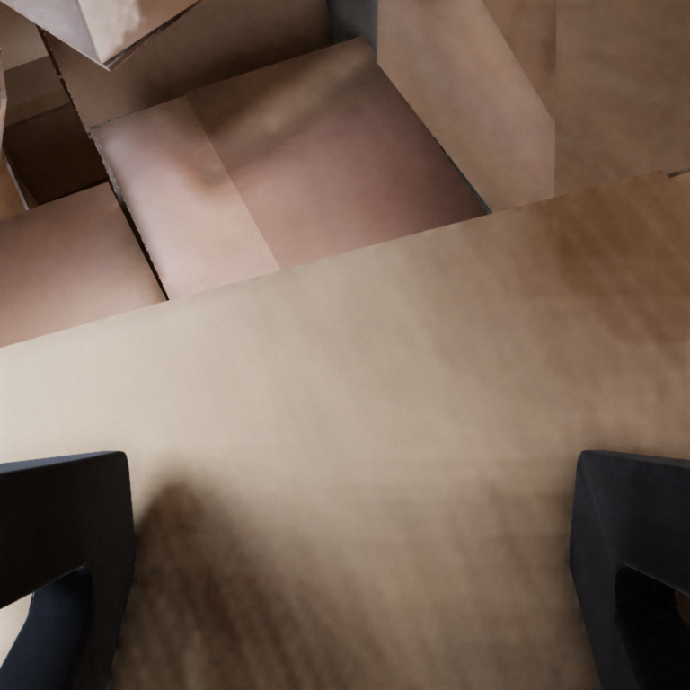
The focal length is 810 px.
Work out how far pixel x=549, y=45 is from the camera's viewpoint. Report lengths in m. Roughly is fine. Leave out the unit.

0.30

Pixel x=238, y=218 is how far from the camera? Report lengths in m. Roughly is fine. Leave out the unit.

0.46

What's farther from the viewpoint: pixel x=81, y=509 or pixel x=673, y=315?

pixel x=673, y=315

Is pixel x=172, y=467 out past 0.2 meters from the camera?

No

